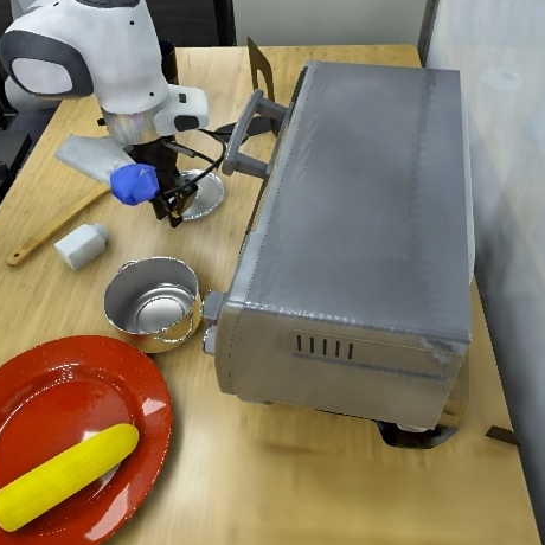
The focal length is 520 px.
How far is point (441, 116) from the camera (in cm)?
57.6
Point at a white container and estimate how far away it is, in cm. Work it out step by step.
Pixel: (93, 244)
Edge pixels: (62, 259), (106, 228)
Size in the image = √((106 − 62)² + (259 − 228)²) = 54 px
True size ≈ 7.5 cm
Distance = focal length × true size / size in the image = 520 × 7.5 / 54 = 72.2 cm
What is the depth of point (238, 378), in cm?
51.5
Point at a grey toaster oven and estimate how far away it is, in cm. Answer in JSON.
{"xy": [341, 211], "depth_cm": 48.2}
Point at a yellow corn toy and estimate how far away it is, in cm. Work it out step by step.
Pixel: (23, 495)
Edge pixels: (55, 457), (76, 491)
Size in the image = √((76 − 55)² + (491 − 457)²) = 40 px
True size ≈ 4.1 cm
Distance = focal length × true size / size in the image = 520 × 4.1 / 40 = 53.3 cm
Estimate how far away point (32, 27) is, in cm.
56.4
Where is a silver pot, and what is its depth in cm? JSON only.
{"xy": [161, 308], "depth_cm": 71.3}
